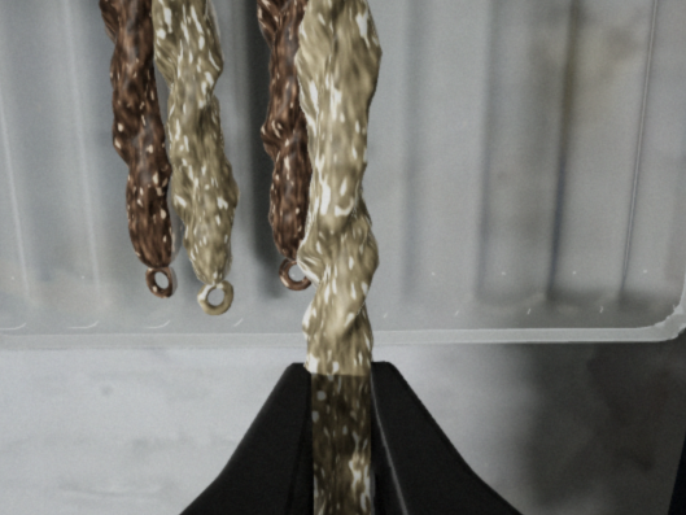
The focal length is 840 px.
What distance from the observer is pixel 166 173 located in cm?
15.1

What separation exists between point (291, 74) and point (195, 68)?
0.016 metres

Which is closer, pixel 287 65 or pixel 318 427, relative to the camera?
pixel 318 427

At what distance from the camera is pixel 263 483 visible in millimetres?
79

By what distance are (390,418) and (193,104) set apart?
0.235 ft

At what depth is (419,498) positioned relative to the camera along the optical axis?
0.249ft

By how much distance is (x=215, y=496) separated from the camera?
0.076m

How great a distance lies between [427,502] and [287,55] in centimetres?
9.1

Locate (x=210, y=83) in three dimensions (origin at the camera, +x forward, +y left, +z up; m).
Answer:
(0.141, 0.022, 0.029)

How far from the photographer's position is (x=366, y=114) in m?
0.099

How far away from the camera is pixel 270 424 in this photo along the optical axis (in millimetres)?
92

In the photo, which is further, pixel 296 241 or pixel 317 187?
pixel 296 241

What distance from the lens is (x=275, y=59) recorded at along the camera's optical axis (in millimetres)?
146

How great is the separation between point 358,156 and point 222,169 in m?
0.055

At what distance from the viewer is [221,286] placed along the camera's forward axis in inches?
6.22

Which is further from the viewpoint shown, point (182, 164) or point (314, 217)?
point (182, 164)

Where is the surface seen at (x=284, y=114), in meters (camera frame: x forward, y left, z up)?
(0.146, 0.010, 0.025)

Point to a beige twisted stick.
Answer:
[197, 174]
